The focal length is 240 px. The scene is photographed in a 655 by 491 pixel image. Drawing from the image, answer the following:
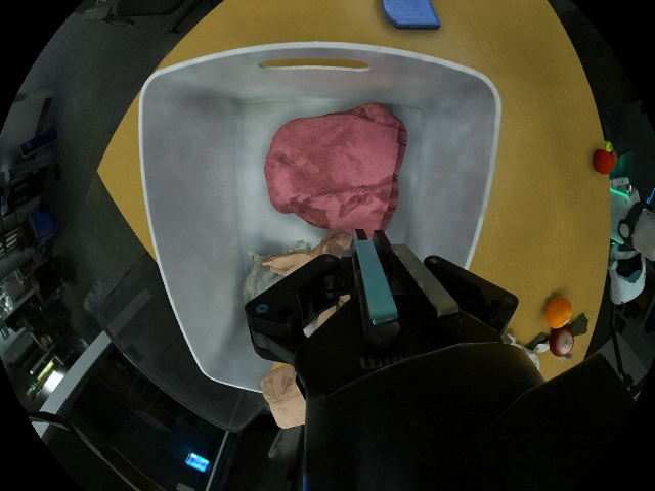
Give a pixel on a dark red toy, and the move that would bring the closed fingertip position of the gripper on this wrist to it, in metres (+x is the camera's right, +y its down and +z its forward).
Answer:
[562, 342], offset (0.553, 0.242, 0.174)

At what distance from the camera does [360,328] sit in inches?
3.24

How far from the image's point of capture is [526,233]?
0.306 meters

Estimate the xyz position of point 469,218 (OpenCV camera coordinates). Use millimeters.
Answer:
(112, -22, 165)

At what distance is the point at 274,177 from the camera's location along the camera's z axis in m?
0.275

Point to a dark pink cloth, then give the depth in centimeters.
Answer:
[344,165], 24.2 centimeters

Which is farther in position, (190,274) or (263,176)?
(263,176)

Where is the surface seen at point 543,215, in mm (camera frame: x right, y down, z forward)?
(372, -52, 288)

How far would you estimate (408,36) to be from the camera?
0.209 m

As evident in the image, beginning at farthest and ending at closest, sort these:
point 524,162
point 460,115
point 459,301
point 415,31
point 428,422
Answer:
1. point 524,162
2. point 415,31
3. point 460,115
4. point 459,301
5. point 428,422

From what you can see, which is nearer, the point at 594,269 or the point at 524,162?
the point at 524,162

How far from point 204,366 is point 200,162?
27.2 centimetres

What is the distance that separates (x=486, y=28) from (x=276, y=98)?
32.3 cm

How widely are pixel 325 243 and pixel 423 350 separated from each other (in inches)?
7.06

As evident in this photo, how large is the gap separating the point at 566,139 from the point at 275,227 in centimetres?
51.3

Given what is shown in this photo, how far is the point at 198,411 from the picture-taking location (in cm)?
39.8

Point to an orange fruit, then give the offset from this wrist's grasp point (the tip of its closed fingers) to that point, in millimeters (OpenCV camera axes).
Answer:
(563, 312), offset (464, 143, 134)

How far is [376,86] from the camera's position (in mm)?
197

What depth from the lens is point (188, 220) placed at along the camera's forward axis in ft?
0.751

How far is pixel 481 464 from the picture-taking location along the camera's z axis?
0.018 m
